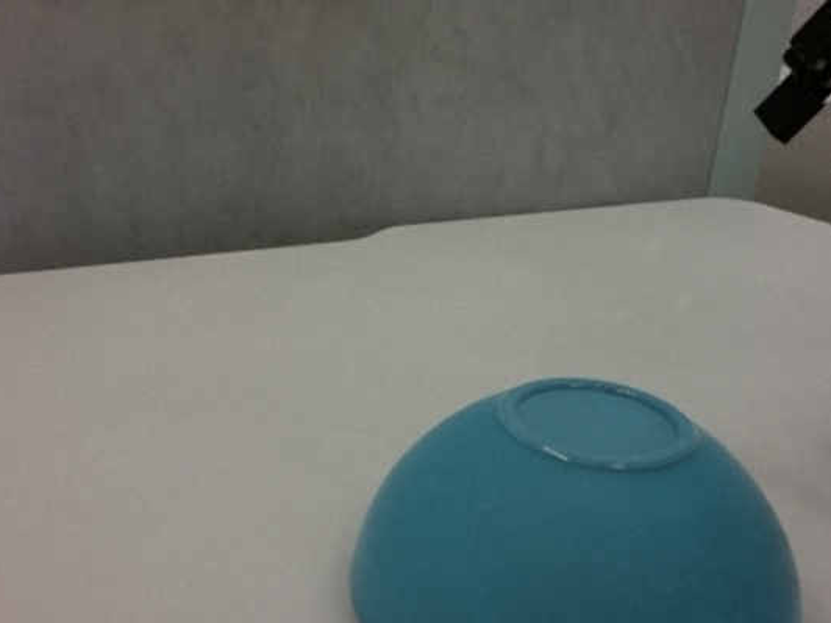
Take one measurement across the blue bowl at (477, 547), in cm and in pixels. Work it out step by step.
Physical span ≈ 13.2 cm
Edge pixels: (350, 563), (794, 563)
Span in pixels = 794 − 350 = 444 px
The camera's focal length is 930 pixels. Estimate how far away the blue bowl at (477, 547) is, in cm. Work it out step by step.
Depth = focal length × physical span / span in pixels = 930 × 13.2 / 444 = 27.6 cm
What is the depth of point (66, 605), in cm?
29.6
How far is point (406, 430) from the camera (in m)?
0.419
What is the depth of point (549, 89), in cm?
78.2
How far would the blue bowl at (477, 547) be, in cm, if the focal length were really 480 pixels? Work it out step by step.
Depth = focal length × physical span / span in pixels = 480 × 13.2 / 444 = 14.3 cm
